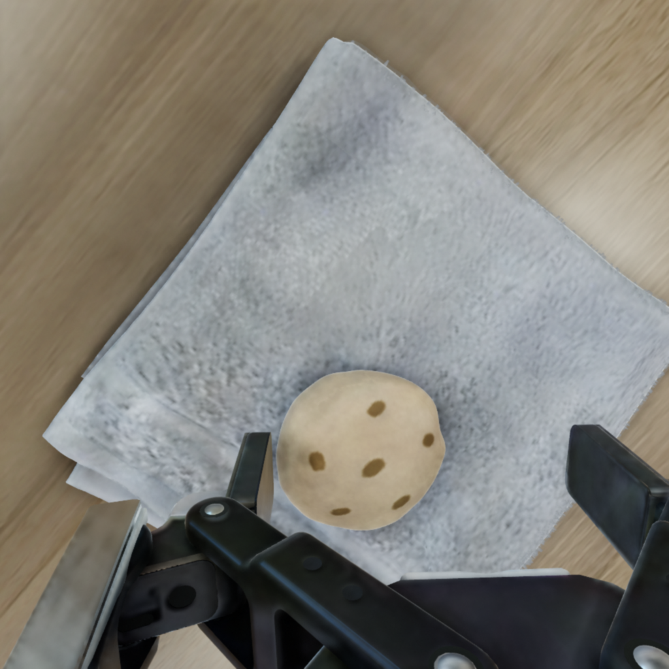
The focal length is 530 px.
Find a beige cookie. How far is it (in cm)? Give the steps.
Location: (350, 436)
Edge pixels: (279, 433), (440, 465)
Apparent span = sqrt((440 - 279)^2 + (465 - 433)^2) = 164 px
Real span: about 5.0 cm
Distance = focal length * real span / apparent span = 530 * 5.0 / 164 = 16.2 cm
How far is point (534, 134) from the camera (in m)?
0.194
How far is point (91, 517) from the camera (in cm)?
9.9
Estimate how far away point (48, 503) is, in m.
0.203
